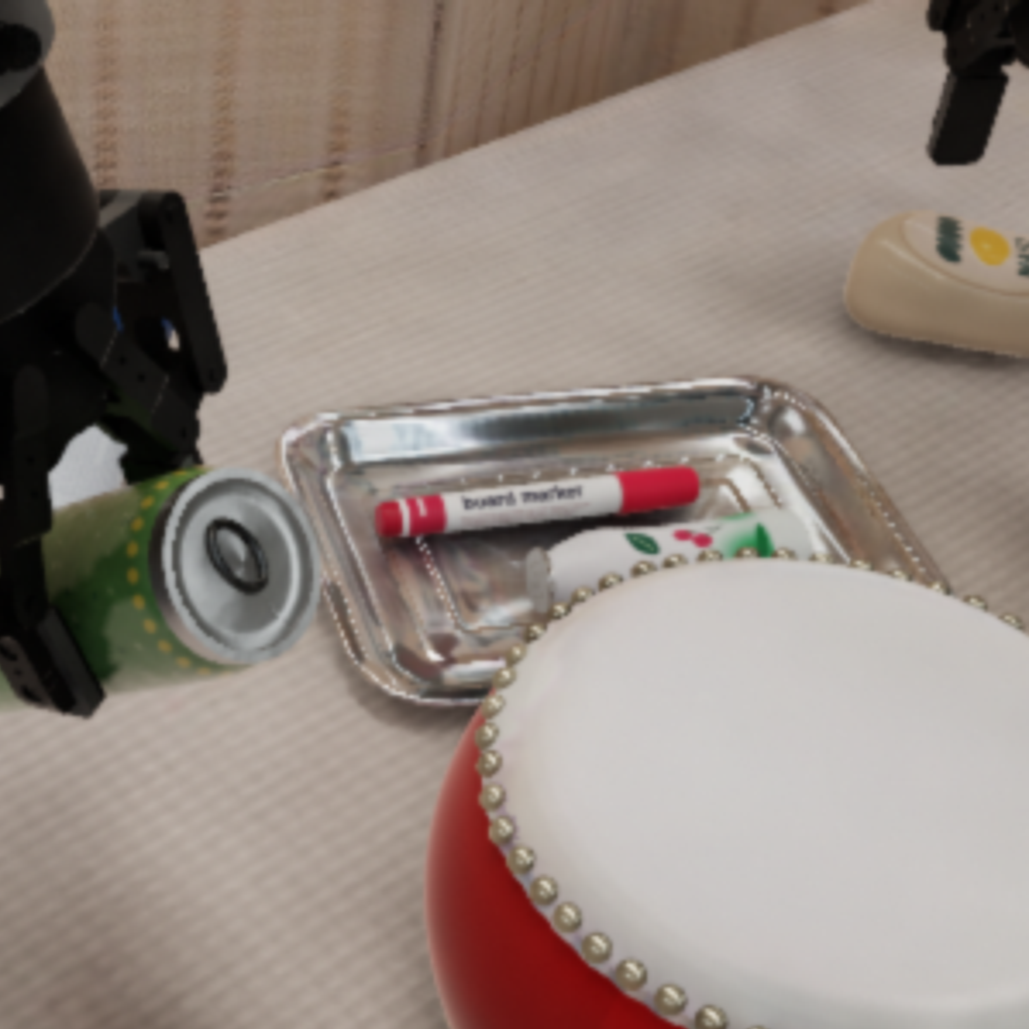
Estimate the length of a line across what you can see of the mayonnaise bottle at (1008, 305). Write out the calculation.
Actual size ≈ 6.0 cm
Edge pixels: (1000, 354), (1020, 234)
Size in the image = sqrt((1020 - 1000)^2 + (354 - 234)^2) = 122 px
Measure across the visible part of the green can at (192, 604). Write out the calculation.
Actual size ≈ 5.4 cm
Edge pixels: (155, 479), (215, 681)
Size in the image = sqrt((215 - 155)^2 + (681 - 479)^2) = 211 px
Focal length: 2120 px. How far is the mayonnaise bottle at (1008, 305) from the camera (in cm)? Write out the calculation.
Depth = focal length * actual size / size in the image = 2120 * 6.0 / 122 = 104.3 cm
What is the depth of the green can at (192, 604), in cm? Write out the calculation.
Depth = focal length * actual size / size in the image = 2120 * 5.4 / 211 = 54.3 cm
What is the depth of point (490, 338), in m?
1.022
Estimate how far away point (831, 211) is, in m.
1.128
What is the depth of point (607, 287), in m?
1.062
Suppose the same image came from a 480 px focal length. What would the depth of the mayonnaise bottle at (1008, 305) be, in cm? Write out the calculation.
Depth = focal length * actual size / size in the image = 480 * 6.0 / 122 = 23.6 cm
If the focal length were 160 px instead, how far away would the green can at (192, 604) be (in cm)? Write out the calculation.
Depth = focal length * actual size / size in the image = 160 * 5.4 / 211 = 4.1 cm
